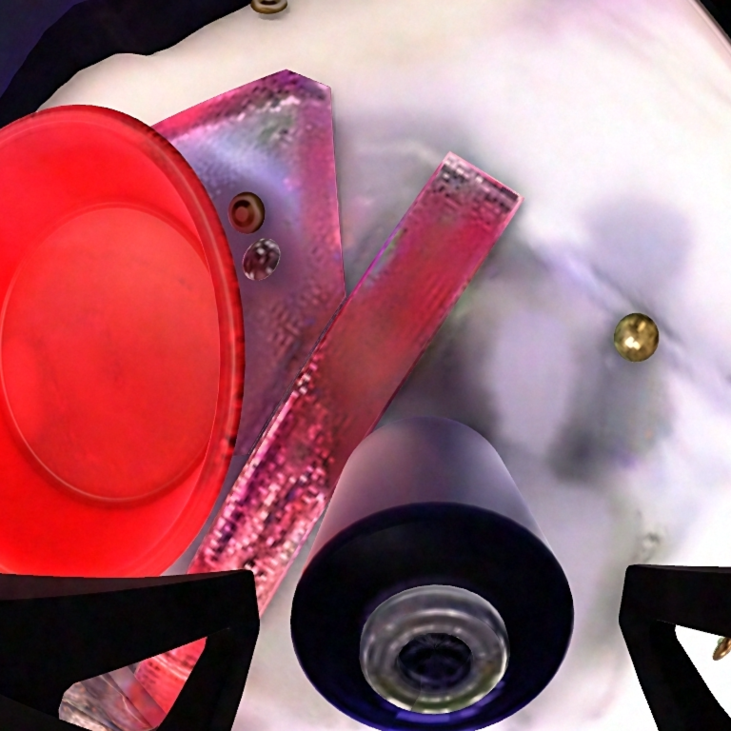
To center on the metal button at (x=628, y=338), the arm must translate right.
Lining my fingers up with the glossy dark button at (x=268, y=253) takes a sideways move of five centimetres left.
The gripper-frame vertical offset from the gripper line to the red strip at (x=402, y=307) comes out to six centimetres up.
